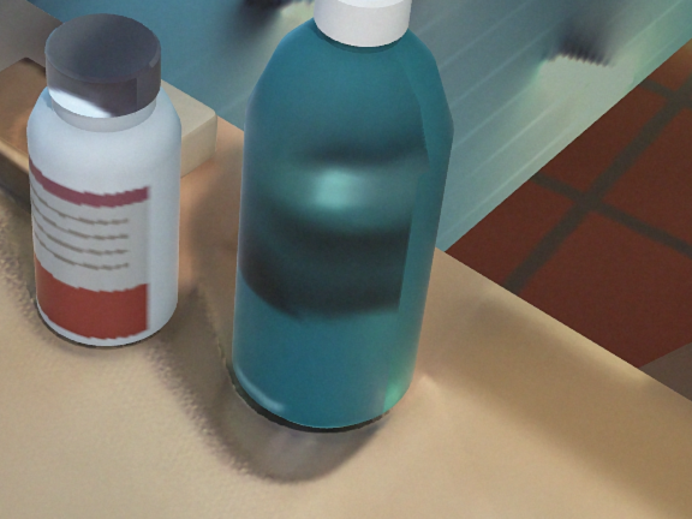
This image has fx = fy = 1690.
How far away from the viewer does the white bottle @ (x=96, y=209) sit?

Around 0.648 metres

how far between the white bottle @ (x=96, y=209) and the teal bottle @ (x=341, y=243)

Around 0.105 metres

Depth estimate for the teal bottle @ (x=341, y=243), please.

Around 0.604 metres

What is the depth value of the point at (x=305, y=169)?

Around 0.586 metres

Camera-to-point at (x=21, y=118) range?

Around 0.752 metres

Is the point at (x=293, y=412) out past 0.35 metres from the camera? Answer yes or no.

Yes

